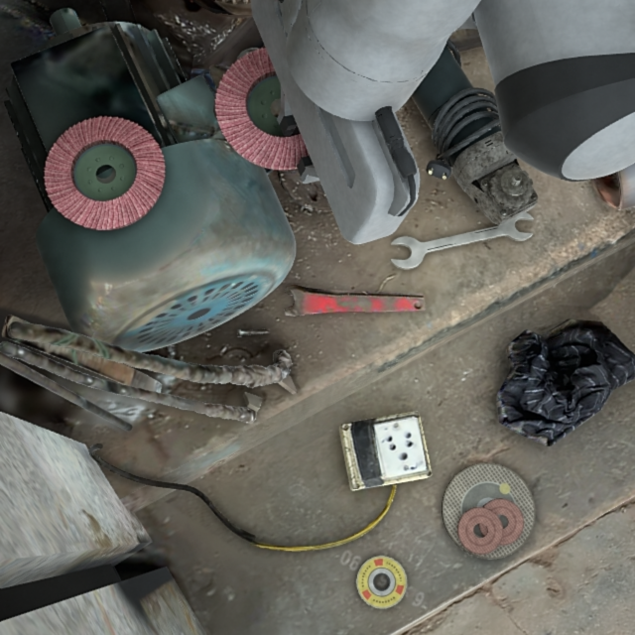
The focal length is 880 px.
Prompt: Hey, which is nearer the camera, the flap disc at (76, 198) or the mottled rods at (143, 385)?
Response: In the comparison between the flap disc at (76, 198) and the mottled rods at (143, 385), the closer to the camera is the flap disc.

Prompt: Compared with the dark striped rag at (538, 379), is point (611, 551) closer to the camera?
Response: No.

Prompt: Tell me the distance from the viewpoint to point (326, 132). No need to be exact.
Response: Measured from the camera, point (326, 132) is 0.59 m away.

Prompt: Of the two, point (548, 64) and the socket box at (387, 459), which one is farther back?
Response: Given point (548, 64) and the socket box at (387, 459), the farther one from the lens is the socket box at (387, 459).

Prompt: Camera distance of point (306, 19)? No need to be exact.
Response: From the lens, point (306, 19) is about 0.51 m away.

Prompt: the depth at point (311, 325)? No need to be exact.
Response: As far as I can tell, point (311, 325) is 0.98 m from the camera.

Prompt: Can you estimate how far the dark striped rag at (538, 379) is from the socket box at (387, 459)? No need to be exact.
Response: The segment joining the socket box at (387, 459) and the dark striped rag at (538, 379) has a length of 0.19 m.

